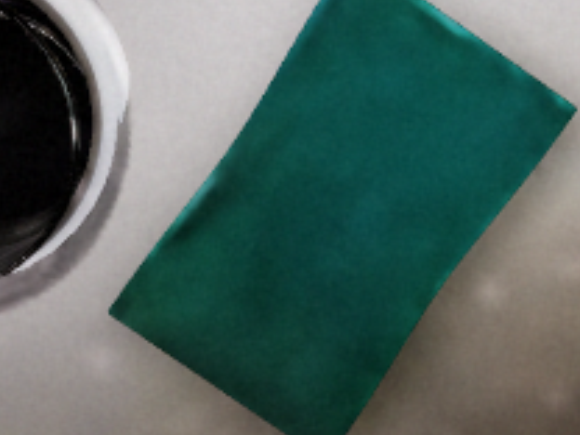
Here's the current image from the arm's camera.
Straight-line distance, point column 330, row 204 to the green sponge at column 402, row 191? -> 1.9 cm
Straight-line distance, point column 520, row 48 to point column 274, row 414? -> 11.6 cm
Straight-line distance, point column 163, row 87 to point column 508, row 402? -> 13.1 cm
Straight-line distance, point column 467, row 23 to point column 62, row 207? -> 12.6 cm
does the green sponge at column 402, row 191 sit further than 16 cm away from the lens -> yes
